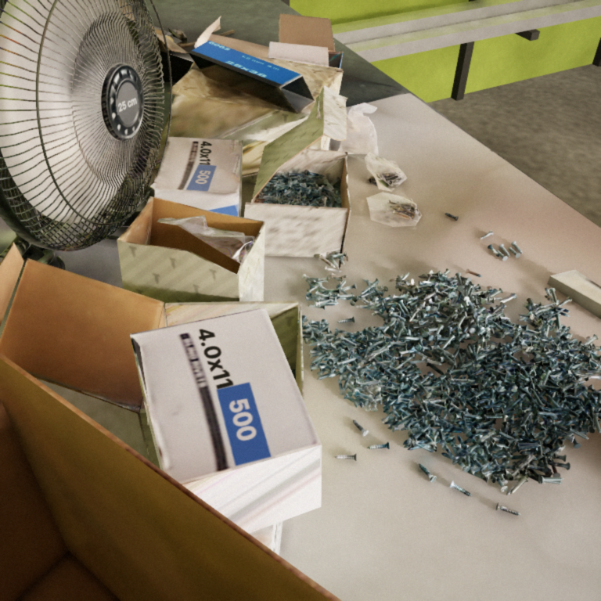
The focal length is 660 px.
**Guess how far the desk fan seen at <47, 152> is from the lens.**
approximately 618 mm

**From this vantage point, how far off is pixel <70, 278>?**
approximately 575 mm

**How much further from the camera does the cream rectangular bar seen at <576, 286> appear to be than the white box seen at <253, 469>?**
approximately 368 mm

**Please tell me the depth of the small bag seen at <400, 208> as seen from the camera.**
approximately 871 mm

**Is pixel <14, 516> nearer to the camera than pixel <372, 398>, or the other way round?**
pixel <14, 516>

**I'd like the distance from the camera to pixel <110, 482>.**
approximately 356 mm

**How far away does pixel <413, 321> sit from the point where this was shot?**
approximately 720 mm

